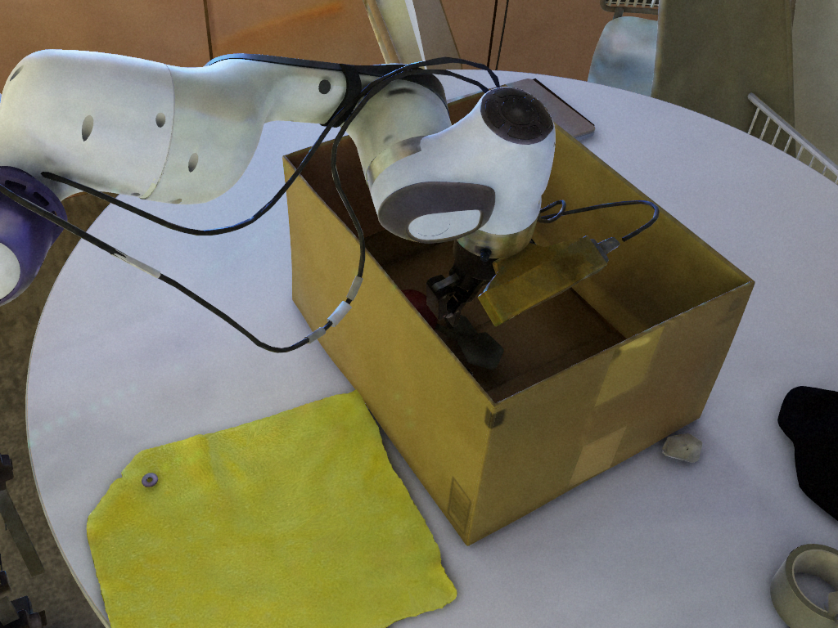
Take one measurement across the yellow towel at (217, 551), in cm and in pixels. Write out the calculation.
Actual size ≈ 36.0 cm
Endpoints: (100, 585), (409, 497)
Size in pixels = √((409 - 100)² + (585 - 497)²) = 321 px
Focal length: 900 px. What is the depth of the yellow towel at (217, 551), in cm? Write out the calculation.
Distance from the camera = focal length · actual size / size in pixels = 900 · 36.0 / 321 = 100.9 cm
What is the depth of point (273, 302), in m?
1.31
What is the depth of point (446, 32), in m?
2.21
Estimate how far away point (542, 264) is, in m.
0.94
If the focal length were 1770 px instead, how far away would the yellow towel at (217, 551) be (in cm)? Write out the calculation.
Distance from the camera = focal length · actual size / size in pixels = 1770 · 36.0 / 321 = 198.5 cm
